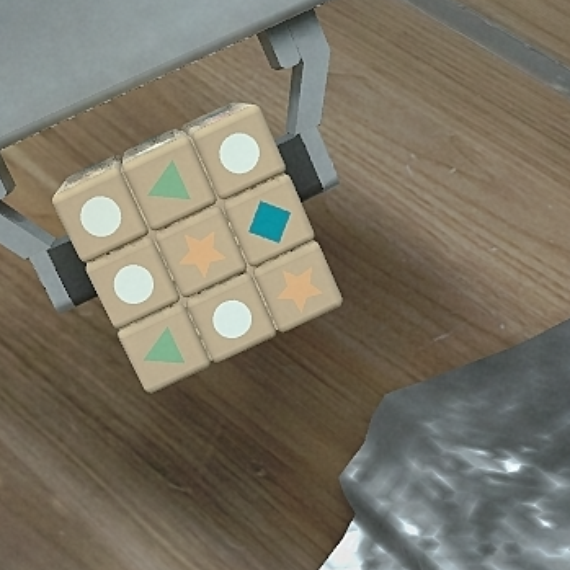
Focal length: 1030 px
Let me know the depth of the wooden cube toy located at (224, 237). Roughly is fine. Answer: 26cm
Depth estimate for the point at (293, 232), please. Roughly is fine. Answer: 26cm
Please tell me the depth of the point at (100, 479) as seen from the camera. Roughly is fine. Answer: 43cm
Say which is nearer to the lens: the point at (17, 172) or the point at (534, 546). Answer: the point at (534, 546)
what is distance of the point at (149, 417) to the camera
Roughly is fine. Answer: 45cm
